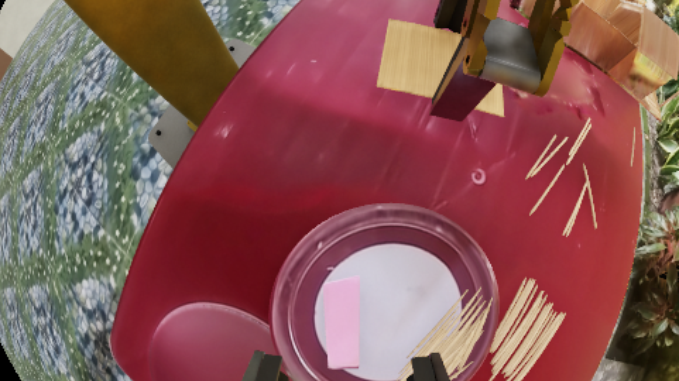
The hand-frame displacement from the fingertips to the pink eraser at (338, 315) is 0.7 cm to the left, 1.1 cm down and 4.4 cm forward.
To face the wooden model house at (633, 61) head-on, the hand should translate 32.0 cm to the right and 18.5 cm up.
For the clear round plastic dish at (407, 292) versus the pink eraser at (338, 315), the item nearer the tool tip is the pink eraser.
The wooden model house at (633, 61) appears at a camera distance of 16.9 cm.
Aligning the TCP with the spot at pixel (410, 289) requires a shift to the right.
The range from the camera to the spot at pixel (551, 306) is 14.9 cm.
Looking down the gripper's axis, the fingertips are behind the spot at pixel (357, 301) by 4.9 cm.
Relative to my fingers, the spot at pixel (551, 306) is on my right.
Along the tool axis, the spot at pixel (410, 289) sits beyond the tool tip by 6.0 cm.
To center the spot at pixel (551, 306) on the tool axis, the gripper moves 15.1 cm to the right and 2.9 cm down.
